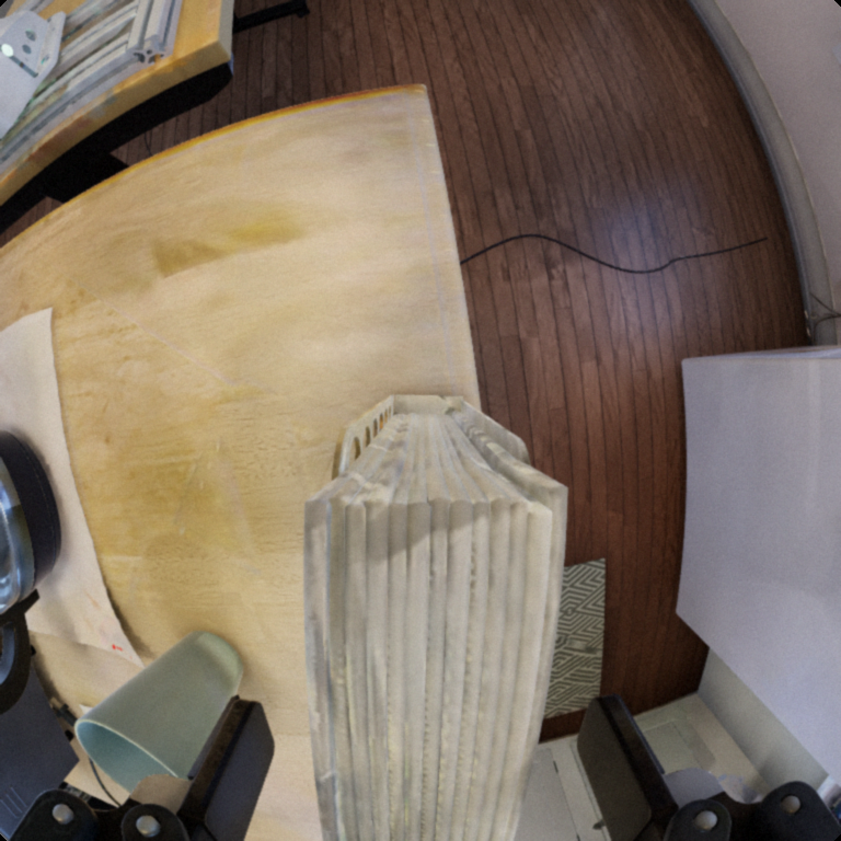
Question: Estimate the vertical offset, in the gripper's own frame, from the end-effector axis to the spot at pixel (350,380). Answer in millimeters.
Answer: up: 78 millimeters

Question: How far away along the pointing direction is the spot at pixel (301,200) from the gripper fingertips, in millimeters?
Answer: 152 millimeters

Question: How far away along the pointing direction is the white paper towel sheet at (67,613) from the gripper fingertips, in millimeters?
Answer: 146 millimeters

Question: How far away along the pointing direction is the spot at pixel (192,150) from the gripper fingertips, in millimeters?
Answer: 154 millimeters

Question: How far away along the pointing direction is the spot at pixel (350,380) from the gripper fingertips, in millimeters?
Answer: 150 millimeters

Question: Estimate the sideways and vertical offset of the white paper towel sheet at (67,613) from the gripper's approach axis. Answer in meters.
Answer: left: 0.336 meters / down: 0.129 meters

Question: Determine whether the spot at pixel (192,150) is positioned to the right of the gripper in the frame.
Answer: nope

